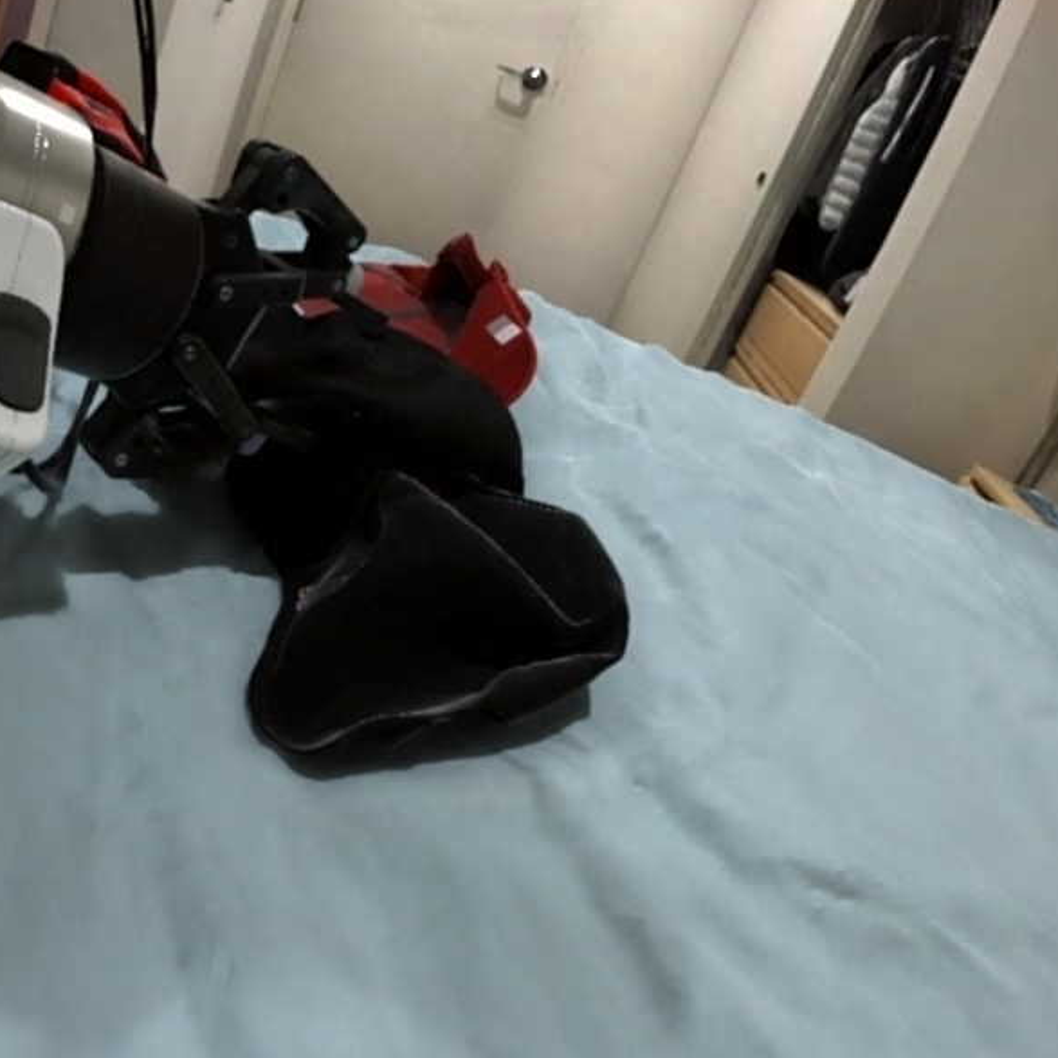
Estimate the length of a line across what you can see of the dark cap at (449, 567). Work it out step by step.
Actual size ≈ 15.5 cm
Opposite edges: (283, 586), (607, 550)
Size in pixels = √((607 − 283)² + (586 − 550)²) = 326 px
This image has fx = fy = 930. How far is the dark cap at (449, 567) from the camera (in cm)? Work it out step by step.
Distance from the camera = focal length × actual size ÷ size in pixels = 930 × 15.5 ÷ 326 = 44.2 cm
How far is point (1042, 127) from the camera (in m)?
1.46
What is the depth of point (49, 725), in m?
0.29
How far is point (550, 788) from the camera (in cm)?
36.2
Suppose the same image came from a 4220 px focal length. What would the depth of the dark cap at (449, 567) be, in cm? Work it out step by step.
Distance from the camera = focal length × actual size ÷ size in pixels = 4220 × 15.5 ÷ 326 = 200.6 cm
